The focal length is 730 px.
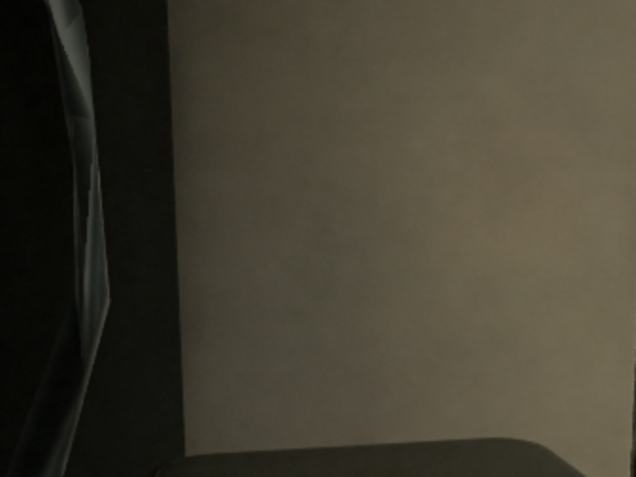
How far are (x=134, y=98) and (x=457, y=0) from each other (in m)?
0.276

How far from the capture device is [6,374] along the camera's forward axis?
37.2cm

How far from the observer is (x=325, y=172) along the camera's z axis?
0.649 meters

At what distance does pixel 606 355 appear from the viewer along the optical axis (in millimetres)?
624

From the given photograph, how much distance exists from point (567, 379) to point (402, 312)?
0.539 ft

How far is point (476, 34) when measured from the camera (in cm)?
63.4

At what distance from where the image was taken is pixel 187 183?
661 mm

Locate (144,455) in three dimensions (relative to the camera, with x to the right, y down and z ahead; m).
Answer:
(-0.123, 0.160, 0.549)

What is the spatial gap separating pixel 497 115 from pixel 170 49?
0.910 ft

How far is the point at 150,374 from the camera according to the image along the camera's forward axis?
569 millimetres

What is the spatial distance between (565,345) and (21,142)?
45.3 cm

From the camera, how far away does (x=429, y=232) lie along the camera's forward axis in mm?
640

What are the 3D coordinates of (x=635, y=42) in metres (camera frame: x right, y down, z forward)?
(0.278, -0.173, 0.619)

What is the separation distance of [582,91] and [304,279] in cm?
29.5

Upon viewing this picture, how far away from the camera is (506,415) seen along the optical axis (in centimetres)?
63.5

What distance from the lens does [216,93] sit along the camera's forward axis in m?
0.658

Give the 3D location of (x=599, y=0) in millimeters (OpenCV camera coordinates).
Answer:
(245, -206, 622)

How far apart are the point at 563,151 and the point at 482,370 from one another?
209 mm
